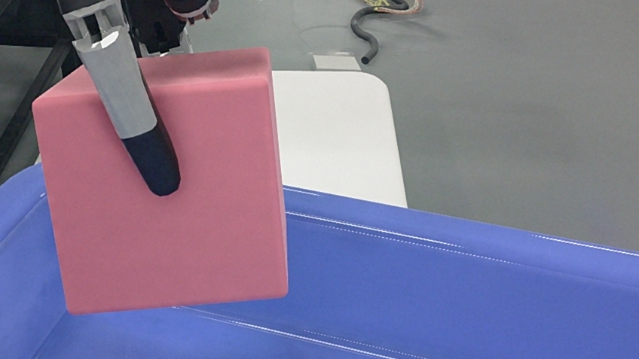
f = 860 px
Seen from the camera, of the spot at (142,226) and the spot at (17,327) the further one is the spot at (17,327).
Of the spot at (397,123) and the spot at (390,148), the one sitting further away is the spot at (397,123).
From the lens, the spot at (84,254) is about 22 cm away.
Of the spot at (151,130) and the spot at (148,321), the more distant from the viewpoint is the spot at (148,321).
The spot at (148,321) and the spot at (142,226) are 10 cm apart.
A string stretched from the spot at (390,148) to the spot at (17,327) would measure 107 cm.
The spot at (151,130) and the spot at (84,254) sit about 4 cm from each other.
